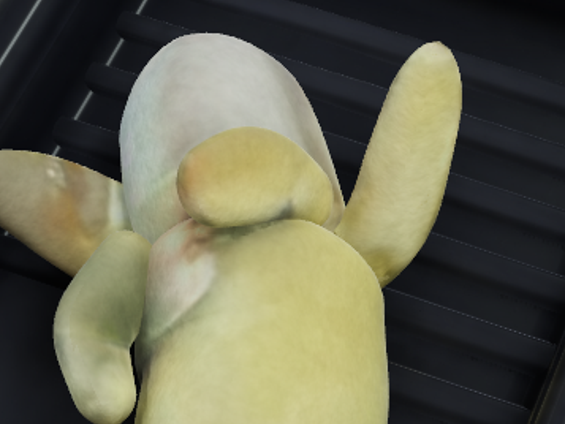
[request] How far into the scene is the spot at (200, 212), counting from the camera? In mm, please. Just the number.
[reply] 460
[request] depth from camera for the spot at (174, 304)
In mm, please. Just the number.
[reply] 467
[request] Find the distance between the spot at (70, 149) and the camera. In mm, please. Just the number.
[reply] 542
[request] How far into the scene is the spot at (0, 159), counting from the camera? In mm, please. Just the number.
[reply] 495
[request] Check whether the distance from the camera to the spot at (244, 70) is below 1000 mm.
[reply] Yes.
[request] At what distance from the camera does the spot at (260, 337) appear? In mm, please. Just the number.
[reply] 457
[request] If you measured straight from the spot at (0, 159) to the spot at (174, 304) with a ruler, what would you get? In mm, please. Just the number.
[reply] 53
